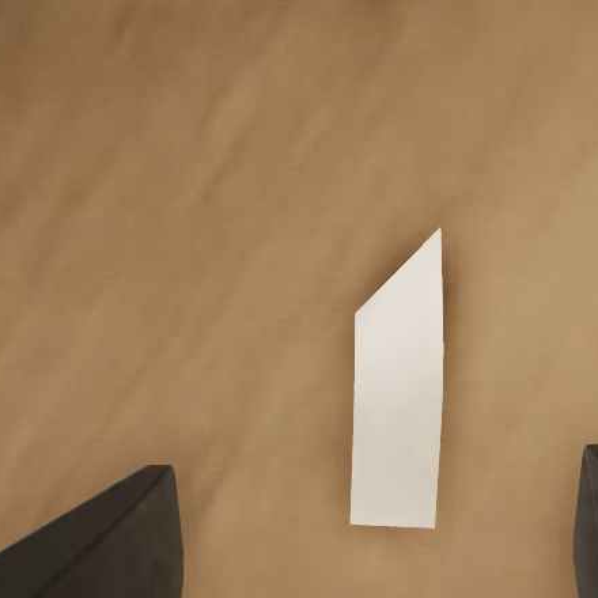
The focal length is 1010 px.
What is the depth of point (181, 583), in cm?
10.7
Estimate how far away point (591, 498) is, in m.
0.10
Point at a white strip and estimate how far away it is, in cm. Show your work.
Pixel: (402, 461)
Edge pixels: (394, 525), (400, 266)
Size in pixels = √((400 - 394)² + (525 - 266)²) = 259 px
Actual size ≈ 3.4 cm
Depth = focal length · actual size / size in pixels = 1010 · 3.4 / 259 = 13.3 cm
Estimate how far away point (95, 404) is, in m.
0.14
